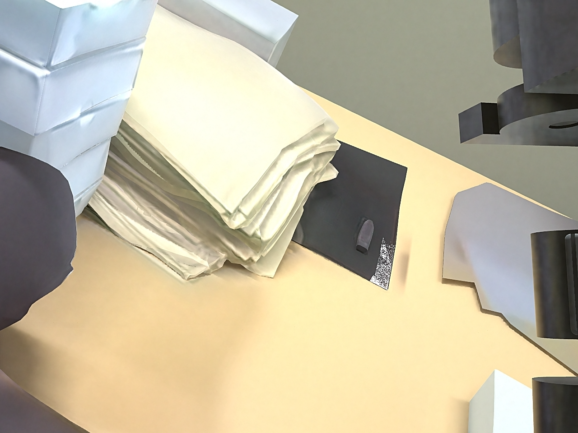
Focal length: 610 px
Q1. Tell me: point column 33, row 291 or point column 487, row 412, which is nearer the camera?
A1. point column 33, row 291

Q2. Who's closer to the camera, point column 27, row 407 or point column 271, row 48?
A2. point column 27, row 407

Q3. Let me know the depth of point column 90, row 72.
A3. roughly 40.1 centimetres

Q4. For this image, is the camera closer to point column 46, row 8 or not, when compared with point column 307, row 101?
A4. yep

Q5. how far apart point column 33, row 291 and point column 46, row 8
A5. roughly 15.4 centimetres

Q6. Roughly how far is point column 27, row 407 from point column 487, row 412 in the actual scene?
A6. roughly 33.5 centimetres

